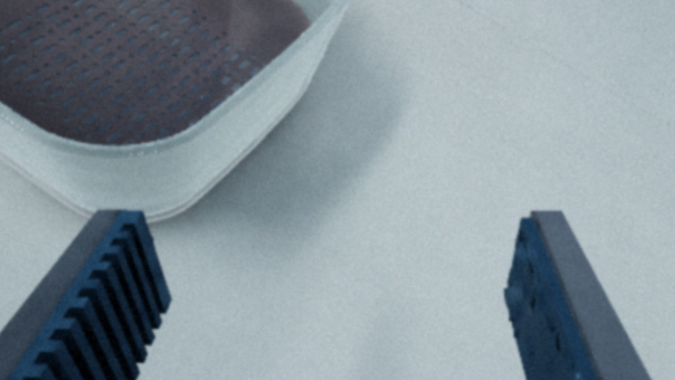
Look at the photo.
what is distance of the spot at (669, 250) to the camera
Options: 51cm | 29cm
29cm
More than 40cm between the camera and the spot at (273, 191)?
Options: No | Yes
No
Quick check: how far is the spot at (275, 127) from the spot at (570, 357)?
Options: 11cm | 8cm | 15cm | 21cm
21cm
